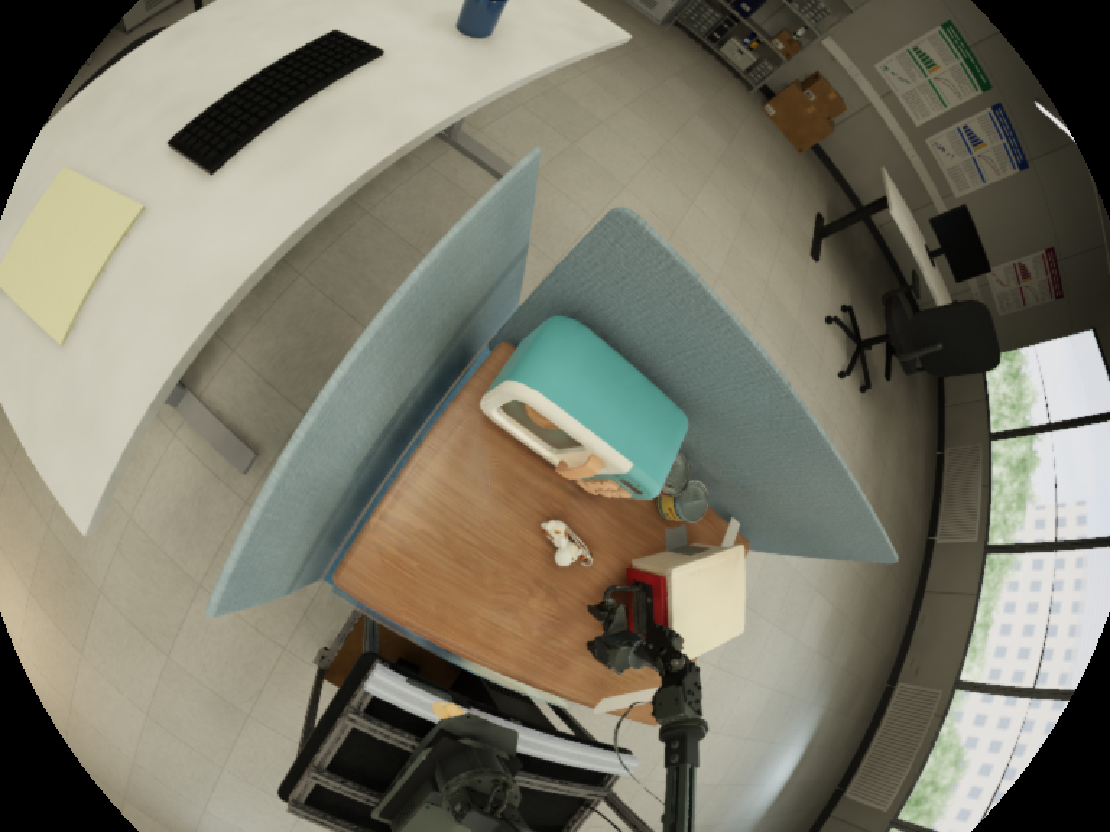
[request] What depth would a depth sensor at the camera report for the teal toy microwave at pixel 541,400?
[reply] ~38.2 cm
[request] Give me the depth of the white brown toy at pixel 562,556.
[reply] ~49.9 cm
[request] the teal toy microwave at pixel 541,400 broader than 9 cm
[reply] yes
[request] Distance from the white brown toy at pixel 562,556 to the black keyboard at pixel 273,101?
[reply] ~77.2 cm
